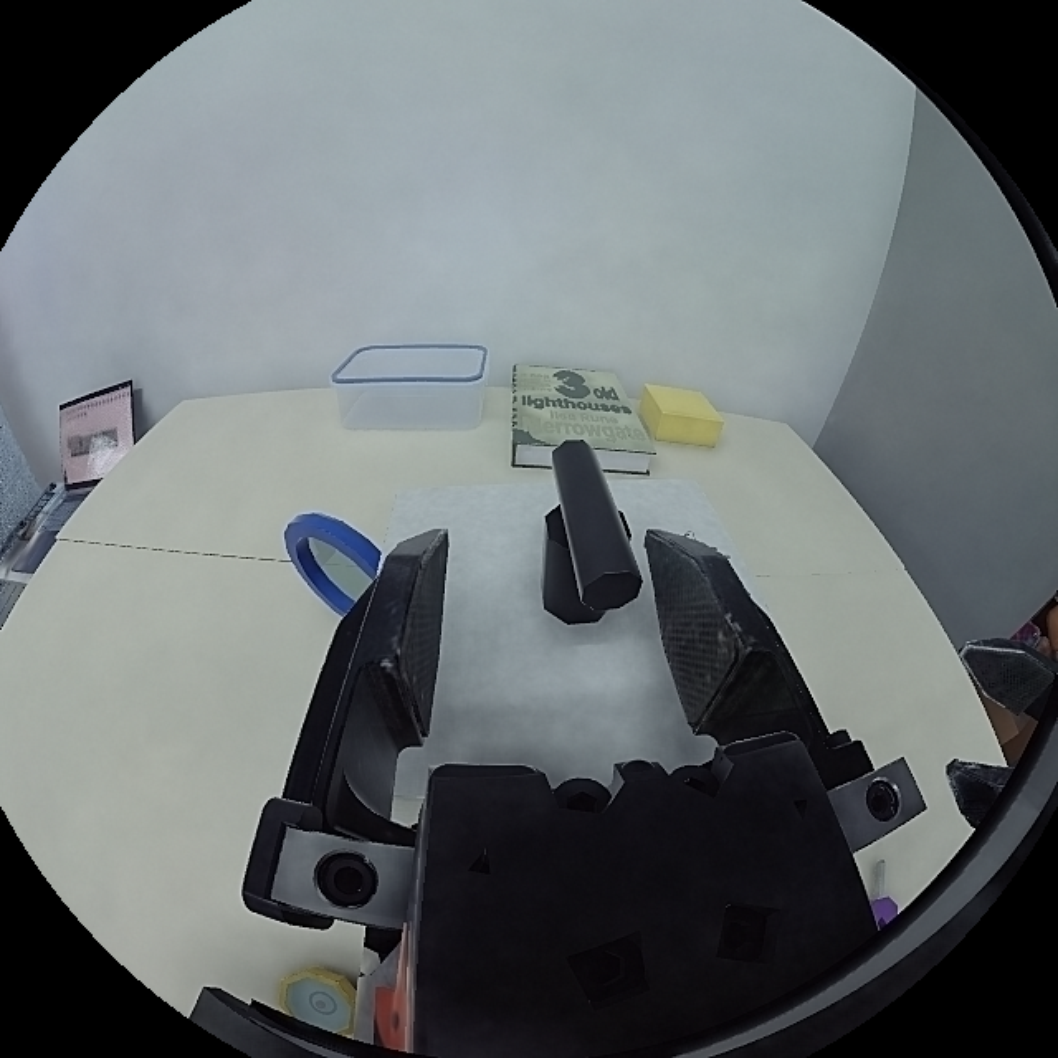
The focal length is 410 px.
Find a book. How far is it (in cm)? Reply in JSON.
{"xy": [579, 402], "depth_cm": 53.1}
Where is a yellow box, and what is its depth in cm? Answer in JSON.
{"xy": [683, 410], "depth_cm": 52.3}
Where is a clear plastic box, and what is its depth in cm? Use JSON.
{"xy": [427, 371], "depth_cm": 48.4}
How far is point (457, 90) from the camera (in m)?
0.330
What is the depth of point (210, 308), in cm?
51.9
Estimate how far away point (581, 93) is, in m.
0.336
